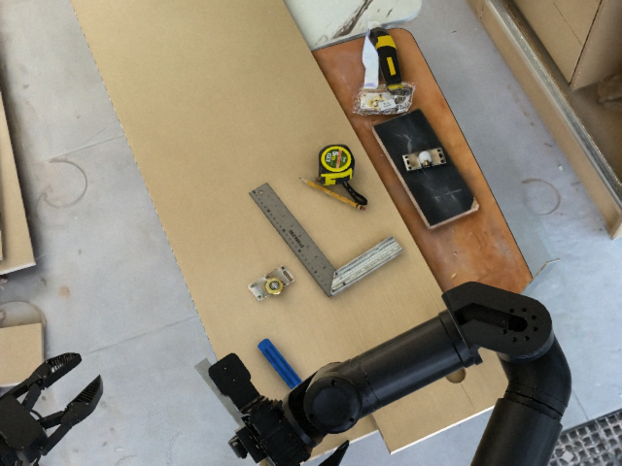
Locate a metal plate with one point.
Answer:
(276, 282)

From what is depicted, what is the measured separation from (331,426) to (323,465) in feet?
1.029

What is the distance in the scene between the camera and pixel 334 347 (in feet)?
5.142

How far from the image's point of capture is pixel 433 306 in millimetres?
1600

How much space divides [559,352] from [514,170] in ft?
5.107

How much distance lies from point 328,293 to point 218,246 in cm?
21.8

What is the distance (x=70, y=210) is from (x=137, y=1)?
2.853 feet

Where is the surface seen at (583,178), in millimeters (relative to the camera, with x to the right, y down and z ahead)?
(761, -153, 2588)

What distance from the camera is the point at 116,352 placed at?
2419 millimetres

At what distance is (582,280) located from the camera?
2.480 meters

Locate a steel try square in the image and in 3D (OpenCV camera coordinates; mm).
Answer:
[316, 267], at (9, 61, 1631)

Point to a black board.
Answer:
[406,134]

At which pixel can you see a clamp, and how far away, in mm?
(276, 356), 1535 mm

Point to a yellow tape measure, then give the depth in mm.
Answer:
(332, 157), 1691 mm

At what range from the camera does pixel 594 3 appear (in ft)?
7.620

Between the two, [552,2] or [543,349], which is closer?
[543,349]

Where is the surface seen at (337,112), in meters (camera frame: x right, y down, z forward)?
(0.052, -0.234, 1.789)

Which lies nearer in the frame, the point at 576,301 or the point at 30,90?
the point at 576,301

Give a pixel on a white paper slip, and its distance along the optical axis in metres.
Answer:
[370, 54], 1.847 metres

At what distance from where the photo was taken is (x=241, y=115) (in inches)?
70.45

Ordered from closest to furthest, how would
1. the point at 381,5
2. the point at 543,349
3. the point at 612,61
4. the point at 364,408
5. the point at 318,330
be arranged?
1. the point at 543,349
2. the point at 364,408
3. the point at 318,330
4. the point at 381,5
5. the point at 612,61

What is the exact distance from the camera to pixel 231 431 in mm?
2316

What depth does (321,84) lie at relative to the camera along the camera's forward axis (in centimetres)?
182.0
